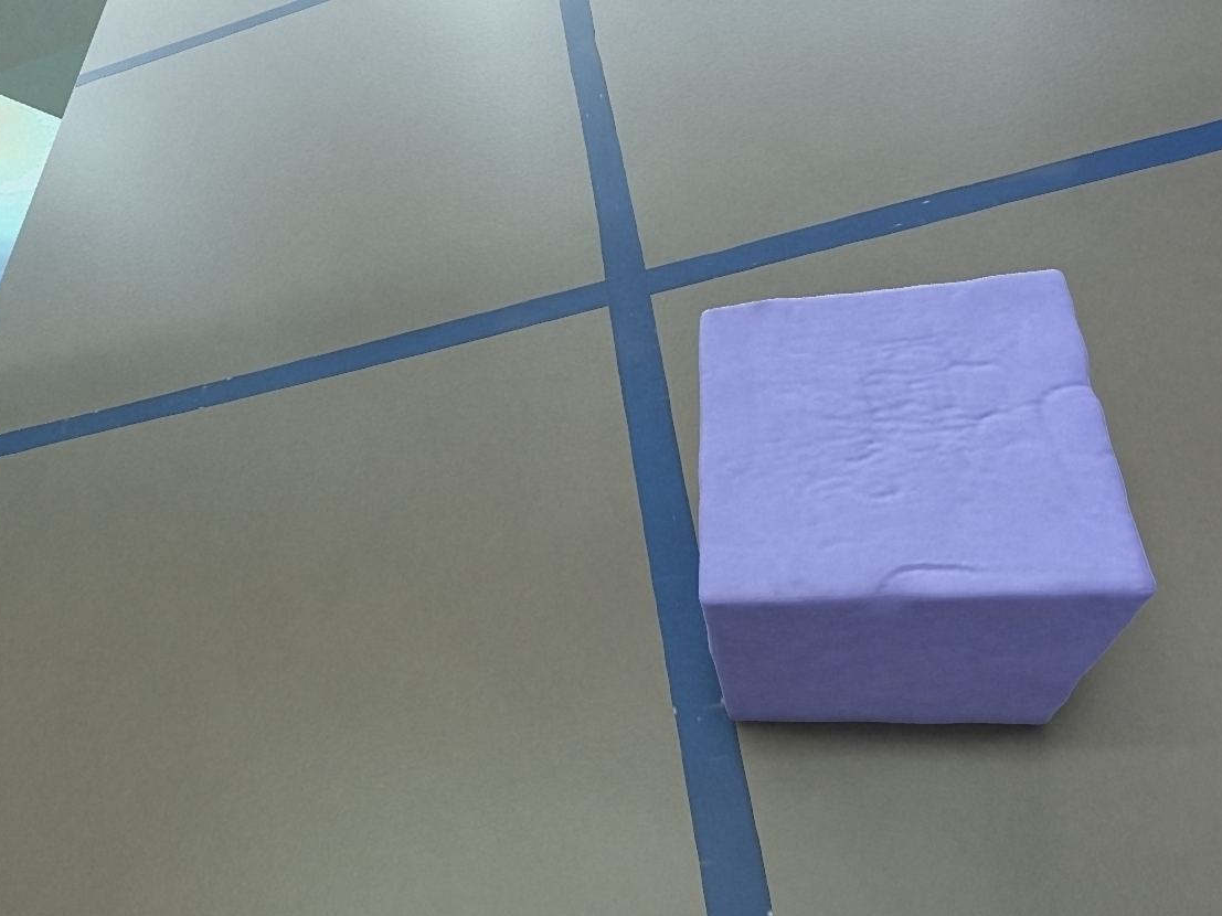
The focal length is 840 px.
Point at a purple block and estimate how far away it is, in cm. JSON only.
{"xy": [888, 457], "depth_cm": 13.0}
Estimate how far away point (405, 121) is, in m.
0.323
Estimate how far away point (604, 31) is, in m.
0.318
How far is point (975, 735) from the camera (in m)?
0.163
